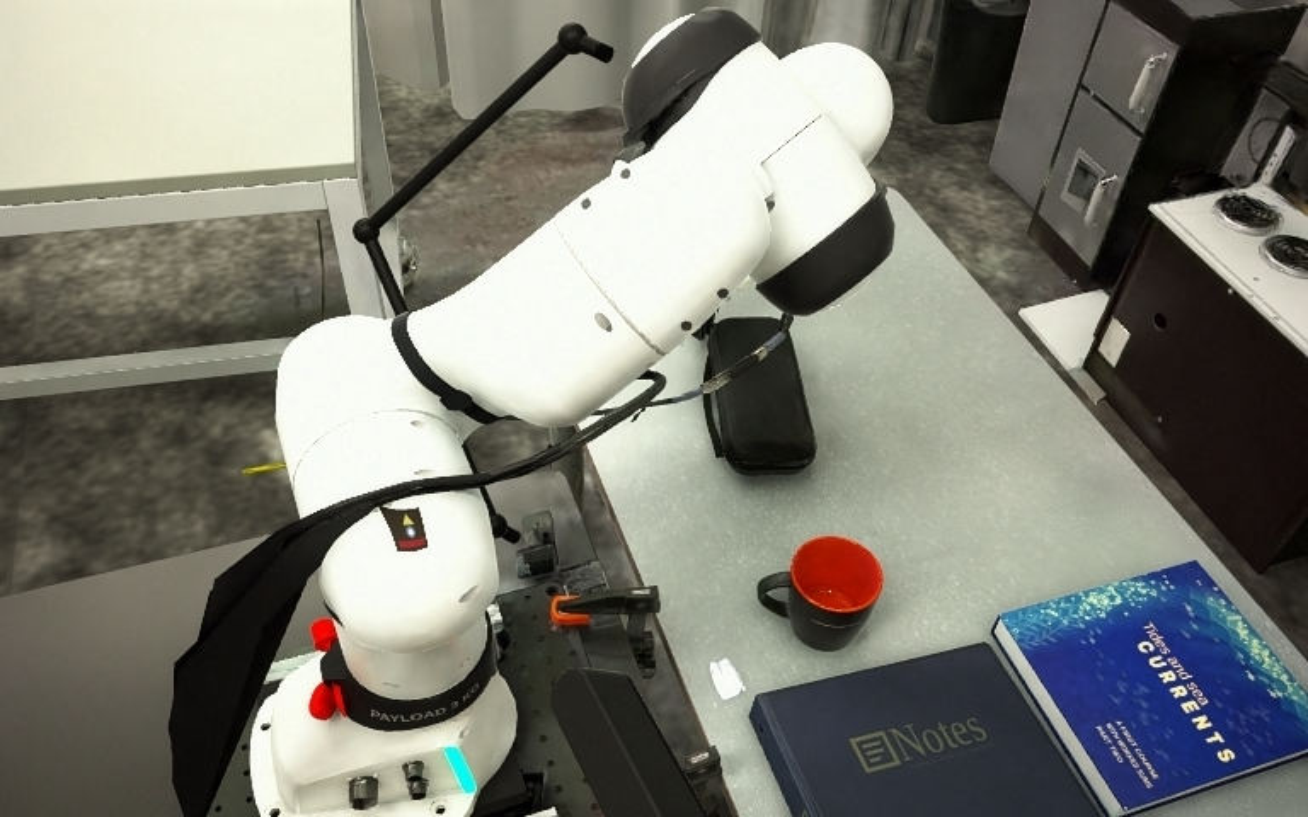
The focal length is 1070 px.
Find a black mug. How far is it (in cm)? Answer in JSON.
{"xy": [835, 617], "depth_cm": 100.9}
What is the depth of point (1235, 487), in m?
2.111
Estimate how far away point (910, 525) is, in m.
1.187
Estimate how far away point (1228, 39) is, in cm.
225.8
